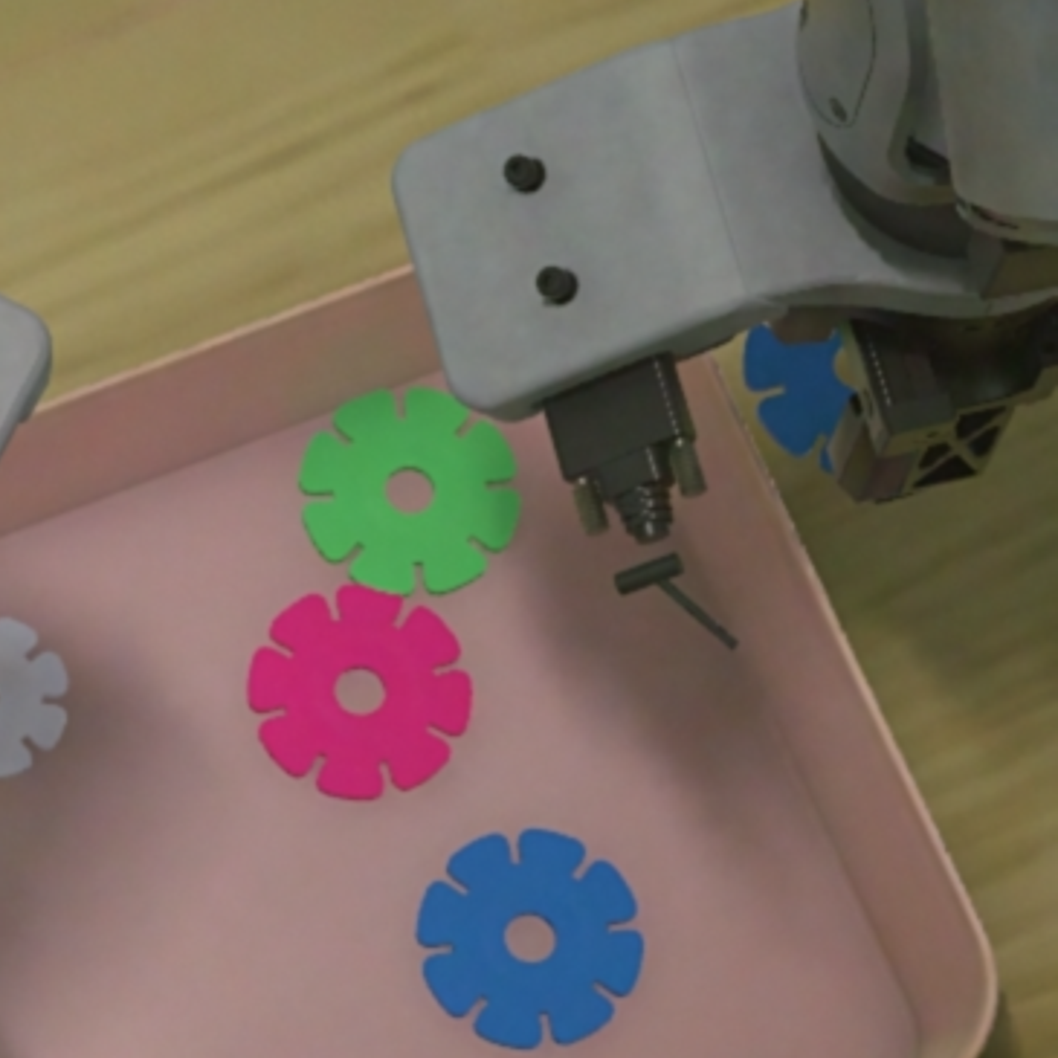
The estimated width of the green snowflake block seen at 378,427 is 40 millimetres.
